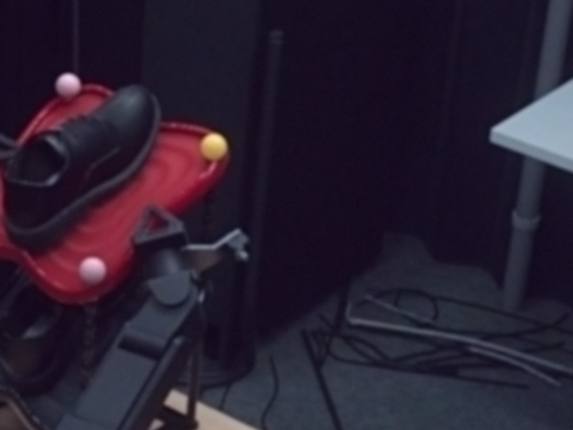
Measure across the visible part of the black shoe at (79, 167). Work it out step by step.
Actual size ≈ 11.3 cm
Opposite edges: (47, 129), (103, 196)
Apparent size = √((103 − 47)² + (196 − 129)²) = 87 px
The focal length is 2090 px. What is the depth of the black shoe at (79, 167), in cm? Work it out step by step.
Distance = focal length × actual size ÷ apparent size = 2090 × 11.3 ÷ 87 = 271.5 cm
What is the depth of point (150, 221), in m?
2.583
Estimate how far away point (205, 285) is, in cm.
273.3
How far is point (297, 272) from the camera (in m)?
4.337
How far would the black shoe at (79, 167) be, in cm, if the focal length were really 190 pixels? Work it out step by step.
Distance = focal length × actual size ÷ apparent size = 190 × 11.3 ÷ 87 = 24.7 cm
